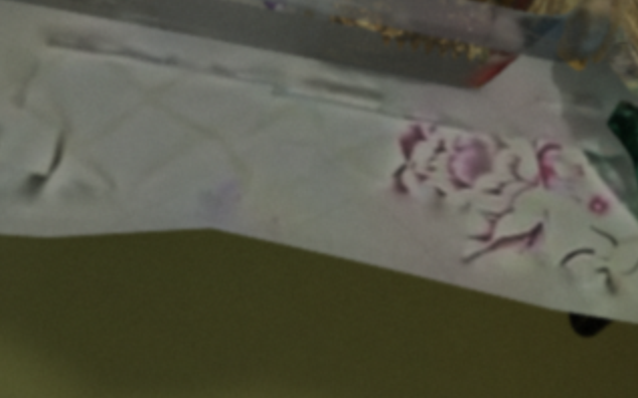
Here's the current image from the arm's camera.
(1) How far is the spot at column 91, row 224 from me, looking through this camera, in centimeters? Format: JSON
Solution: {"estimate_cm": 42}
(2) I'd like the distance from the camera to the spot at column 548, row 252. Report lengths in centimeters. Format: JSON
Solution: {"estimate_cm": 44}
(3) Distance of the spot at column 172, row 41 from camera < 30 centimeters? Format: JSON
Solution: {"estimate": false}
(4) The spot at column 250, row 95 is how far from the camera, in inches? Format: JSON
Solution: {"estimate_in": 18}
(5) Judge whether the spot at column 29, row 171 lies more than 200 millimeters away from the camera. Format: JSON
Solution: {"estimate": true}
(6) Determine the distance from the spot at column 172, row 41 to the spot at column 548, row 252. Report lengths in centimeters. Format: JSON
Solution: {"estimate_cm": 24}
